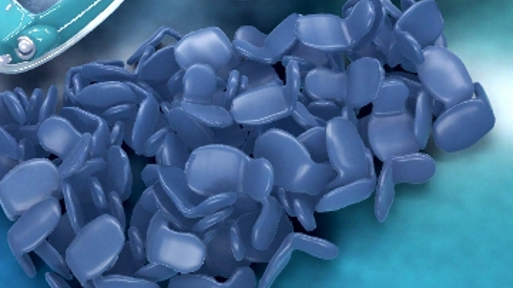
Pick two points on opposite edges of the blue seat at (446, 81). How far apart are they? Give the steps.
Physical size ≈ 4.9 cm
Opposite edges: (428, 46), (458, 102)
Size in the image = sqrt((458 - 428)^2 + (102 - 46)^2) = 64 px
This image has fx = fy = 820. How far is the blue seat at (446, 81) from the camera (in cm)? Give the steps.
Depth = focal length * physical size / size in the image = 820 * 4.9 / 64 = 62.8 cm
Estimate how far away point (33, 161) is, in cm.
63.7
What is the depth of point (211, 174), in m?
0.587
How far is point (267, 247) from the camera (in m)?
0.600
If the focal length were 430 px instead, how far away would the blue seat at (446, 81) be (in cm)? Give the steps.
Depth = focal length * physical size / size in the image = 430 * 4.9 / 64 = 32.9 cm
